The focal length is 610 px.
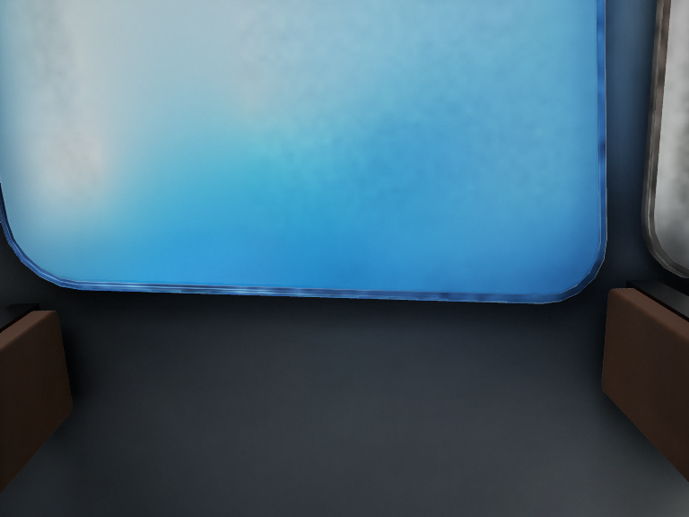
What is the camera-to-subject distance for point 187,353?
0.09 m

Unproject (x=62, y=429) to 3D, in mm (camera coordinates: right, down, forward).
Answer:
(-41, 25, 89)

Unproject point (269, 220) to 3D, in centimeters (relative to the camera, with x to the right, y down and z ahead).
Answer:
(-1.0, -0.5, 7.8)

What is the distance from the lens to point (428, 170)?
0.253ft

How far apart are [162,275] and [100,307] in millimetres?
13

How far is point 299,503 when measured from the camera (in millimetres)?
92

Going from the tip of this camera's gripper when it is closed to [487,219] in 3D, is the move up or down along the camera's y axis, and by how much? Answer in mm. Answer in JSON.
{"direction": "up", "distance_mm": 18}

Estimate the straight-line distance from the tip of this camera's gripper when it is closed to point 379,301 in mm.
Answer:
9

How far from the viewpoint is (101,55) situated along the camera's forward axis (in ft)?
0.24

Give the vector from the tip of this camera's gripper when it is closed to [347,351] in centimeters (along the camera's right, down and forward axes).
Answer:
(0.2, 0.1, 0.3)

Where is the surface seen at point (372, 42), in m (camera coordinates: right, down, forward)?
(0.003, -0.026, 0.074)

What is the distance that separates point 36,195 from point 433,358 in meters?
0.06

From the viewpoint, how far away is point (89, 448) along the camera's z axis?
8.9 centimetres

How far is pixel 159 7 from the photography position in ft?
0.24

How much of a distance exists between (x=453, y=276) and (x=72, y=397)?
0.186 ft

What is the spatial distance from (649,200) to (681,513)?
1.95 inches

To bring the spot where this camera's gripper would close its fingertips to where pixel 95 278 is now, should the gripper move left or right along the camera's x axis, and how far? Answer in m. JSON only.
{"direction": "left", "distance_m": 0.031}

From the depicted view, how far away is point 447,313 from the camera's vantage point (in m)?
0.09

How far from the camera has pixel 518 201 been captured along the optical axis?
3.07 inches

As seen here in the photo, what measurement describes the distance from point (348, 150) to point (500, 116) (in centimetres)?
1.9

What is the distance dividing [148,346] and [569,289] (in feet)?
0.19

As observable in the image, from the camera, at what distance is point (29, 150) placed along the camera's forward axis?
76 mm
